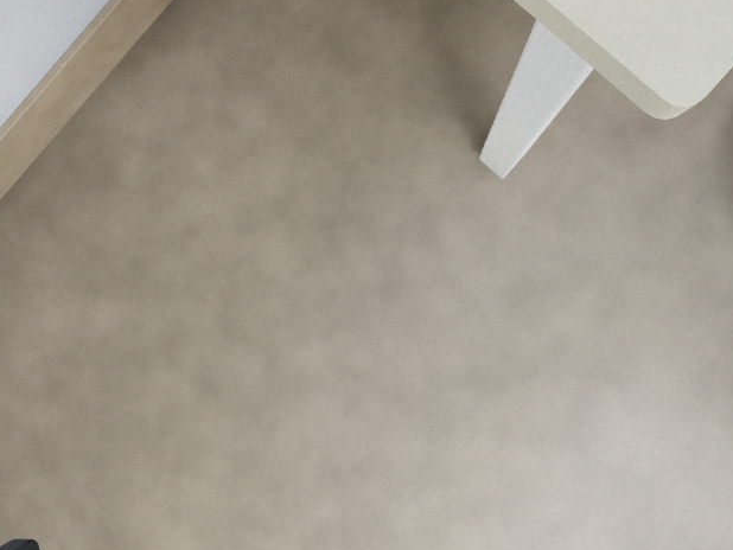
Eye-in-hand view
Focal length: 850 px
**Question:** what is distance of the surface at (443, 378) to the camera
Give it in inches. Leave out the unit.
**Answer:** 40.9

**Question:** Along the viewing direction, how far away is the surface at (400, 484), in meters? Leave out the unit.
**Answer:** 1.043

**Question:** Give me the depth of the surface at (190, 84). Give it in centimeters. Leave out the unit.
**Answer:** 106.0

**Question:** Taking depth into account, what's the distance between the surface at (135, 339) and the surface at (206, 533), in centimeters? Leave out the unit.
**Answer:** 25.9

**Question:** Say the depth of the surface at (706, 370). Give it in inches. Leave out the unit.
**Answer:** 39.9

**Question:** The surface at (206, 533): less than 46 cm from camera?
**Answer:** No

